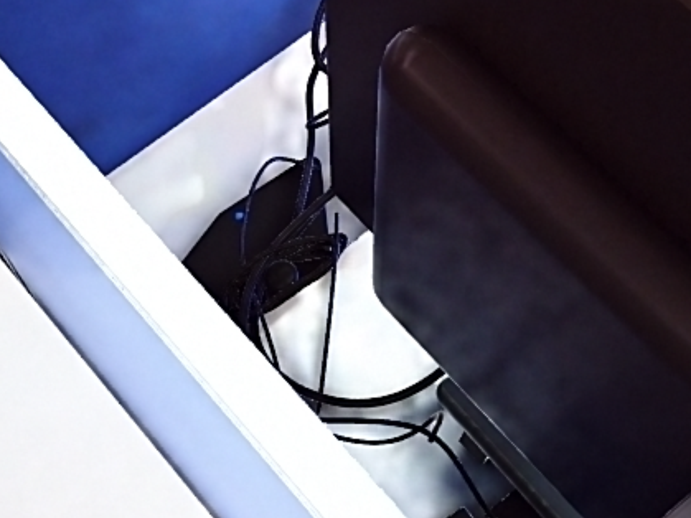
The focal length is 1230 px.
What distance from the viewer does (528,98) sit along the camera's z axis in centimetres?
46.6

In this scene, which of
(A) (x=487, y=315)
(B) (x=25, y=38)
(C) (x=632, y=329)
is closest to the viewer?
(C) (x=632, y=329)

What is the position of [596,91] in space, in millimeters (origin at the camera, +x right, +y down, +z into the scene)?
(88, -59, 426)

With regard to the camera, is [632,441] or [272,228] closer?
[632,441]

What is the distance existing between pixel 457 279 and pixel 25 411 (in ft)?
1.462

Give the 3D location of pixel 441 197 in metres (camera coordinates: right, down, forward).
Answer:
(0.039, -0.025, 0.502)

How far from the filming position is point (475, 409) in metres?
0.761

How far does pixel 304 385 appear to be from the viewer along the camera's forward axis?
828 millimetres

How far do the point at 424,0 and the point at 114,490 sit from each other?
0.492 metres

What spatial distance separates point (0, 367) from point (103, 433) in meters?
0.092

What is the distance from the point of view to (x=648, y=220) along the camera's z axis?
0.438 metres

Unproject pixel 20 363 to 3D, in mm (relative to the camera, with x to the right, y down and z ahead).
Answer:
(-233, 75, 898)

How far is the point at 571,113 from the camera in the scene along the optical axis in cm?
44.9

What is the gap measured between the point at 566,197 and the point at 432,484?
39.5 cm

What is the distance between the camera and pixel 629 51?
1.296 ft

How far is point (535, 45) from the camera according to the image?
0.440 meters

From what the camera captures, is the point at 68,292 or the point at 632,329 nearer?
the point at 632,329

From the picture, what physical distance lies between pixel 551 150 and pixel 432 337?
0.198m

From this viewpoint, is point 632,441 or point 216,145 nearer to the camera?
point 632,441

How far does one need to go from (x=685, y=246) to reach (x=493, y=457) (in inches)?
13.38

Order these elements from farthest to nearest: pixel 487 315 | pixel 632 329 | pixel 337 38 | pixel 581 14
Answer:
pixel 337 38, pixel 487 315, pixel 632 329, pixel 581 14

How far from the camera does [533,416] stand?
579 mm

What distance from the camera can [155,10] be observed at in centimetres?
84.7
